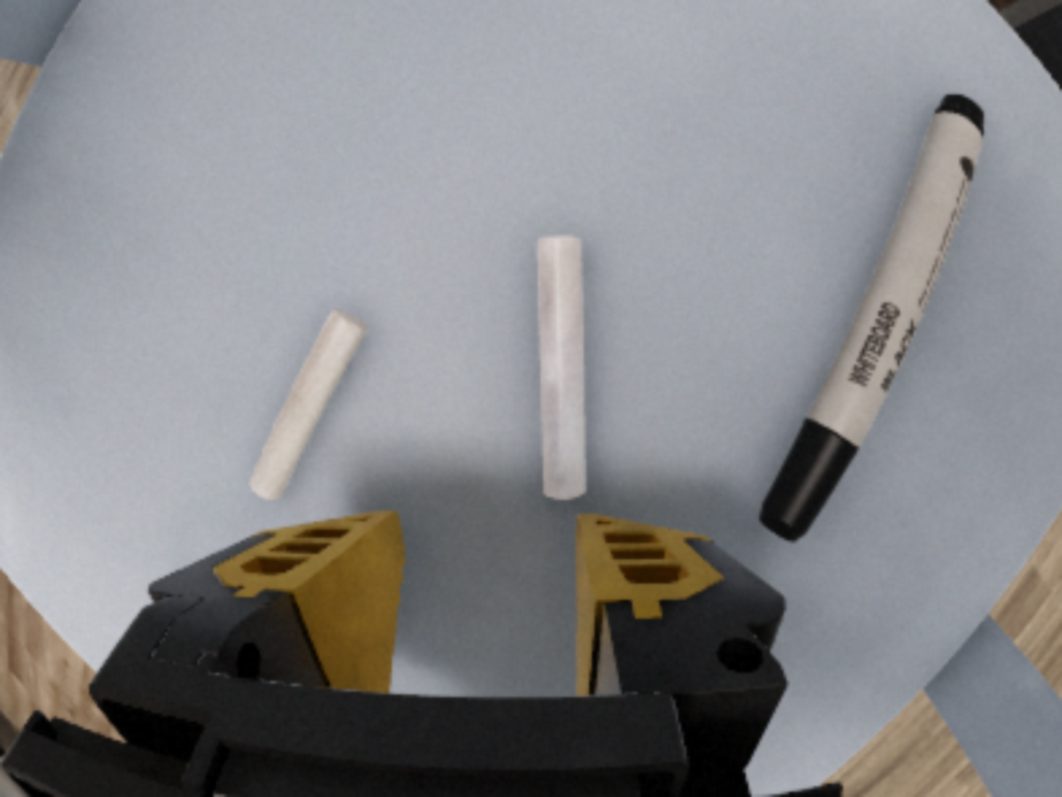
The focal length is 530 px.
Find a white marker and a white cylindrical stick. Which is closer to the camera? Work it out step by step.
White marker: pixel (941, 203), depth ≈ 9.8 cm
White cylindrical stick: pixel (560, 363), depth ≈ 12.0 cm
Comparison: 9.8 < 12.0
Closer: white marker
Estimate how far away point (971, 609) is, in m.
0.14
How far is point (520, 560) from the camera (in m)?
0.14
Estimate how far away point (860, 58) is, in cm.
10.0
